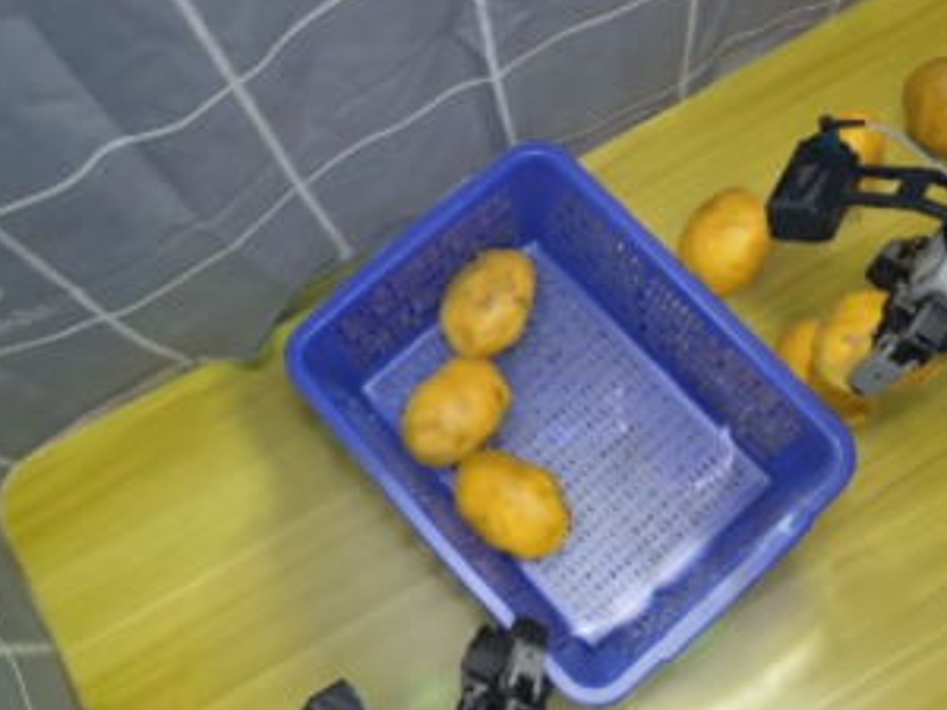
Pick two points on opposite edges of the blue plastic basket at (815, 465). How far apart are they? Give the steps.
True span ≈ 34.7 cm
Edges: (401, 230), (738, 598)
Span in the image = √((738 - 401)² + (598 - 230)²) = 499 px
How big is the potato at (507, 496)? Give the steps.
True span ≈ 9.5 cm
Edges: (467, 456), (558, 547)
Span in the image = √((558 - 467)² + (547 - 456)²) = 129 px
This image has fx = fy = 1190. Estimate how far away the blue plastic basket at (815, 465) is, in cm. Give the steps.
Depth = focal length × true span / span in the image = 1190 × 34.7 / 499 = 82.8 cm
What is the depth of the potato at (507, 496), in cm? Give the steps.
Depth = focal length × true span / span in the image = 1190 × 9.5 / 129 = 87.6 cm
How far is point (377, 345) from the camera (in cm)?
92.1
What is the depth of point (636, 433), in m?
0.923
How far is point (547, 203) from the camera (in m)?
0.923
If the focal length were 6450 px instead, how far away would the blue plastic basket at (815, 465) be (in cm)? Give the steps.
Depth = focal length × true span / span in the image = 6450 × 34.7 / 499 = 448.5 cm
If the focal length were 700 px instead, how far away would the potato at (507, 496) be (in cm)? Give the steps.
Depth = focal length × true span / span in the image = 700 × 9.5 / 129 = 51.6 cm
